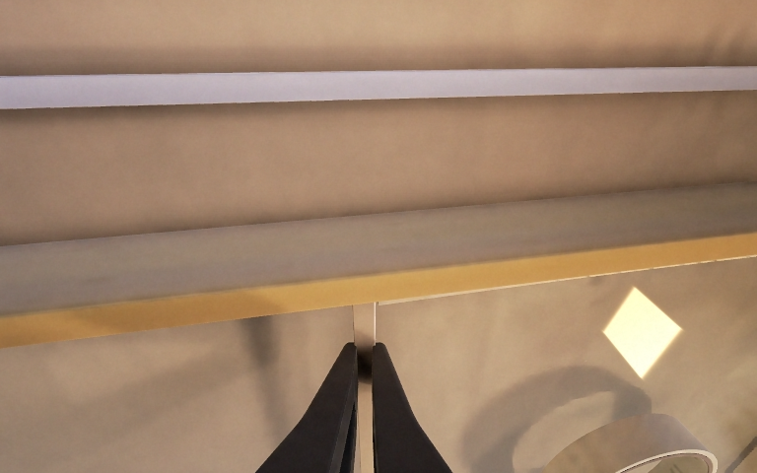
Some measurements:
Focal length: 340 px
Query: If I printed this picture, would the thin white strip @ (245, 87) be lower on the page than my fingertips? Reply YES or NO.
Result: NO
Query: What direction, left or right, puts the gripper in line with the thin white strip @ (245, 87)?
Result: Left
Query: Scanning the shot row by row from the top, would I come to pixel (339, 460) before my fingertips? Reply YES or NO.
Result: NO
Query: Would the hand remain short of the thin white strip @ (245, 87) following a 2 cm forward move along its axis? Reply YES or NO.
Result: NO
